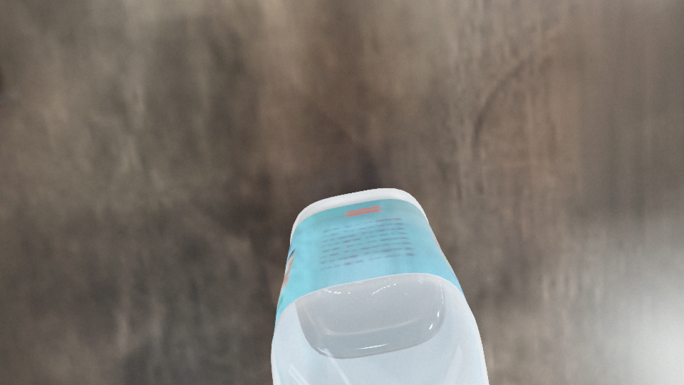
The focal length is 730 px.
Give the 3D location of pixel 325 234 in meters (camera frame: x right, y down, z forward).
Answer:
(-0.006, 0.014, 0.245)

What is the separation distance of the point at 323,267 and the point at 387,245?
0.021 m

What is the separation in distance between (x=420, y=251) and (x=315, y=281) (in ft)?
0.107

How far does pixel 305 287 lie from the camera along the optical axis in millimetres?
203

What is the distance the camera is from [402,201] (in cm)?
27.4

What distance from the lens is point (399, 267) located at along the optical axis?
0.202m

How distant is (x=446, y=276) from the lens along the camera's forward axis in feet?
0.657

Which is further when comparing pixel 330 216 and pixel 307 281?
pixel 330 216

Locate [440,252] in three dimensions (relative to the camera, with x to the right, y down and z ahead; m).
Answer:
(0.030, 0.018, 0.226)

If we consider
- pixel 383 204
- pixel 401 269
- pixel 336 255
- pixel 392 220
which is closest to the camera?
pixel 401 269

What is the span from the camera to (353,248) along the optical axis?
22.4 cm

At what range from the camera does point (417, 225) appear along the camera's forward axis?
0.803 feet

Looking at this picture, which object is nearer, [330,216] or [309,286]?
[309,286]

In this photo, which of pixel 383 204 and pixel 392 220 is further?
pixel 383 204

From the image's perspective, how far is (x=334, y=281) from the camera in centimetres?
20.1

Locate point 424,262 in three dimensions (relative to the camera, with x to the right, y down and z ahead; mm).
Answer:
(23, 20, 205)

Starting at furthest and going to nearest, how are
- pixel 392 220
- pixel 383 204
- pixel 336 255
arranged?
pixel 383 204
pixel 392 220
pixel 336 255

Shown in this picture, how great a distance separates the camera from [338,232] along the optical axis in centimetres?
24.5

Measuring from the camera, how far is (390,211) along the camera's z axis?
25.8cm

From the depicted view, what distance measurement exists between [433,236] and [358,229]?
0.026 metres

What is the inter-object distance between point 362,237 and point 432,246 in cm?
2.3

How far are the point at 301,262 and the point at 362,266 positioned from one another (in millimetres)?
27

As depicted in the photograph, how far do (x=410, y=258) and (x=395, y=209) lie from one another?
5.3 centimetres
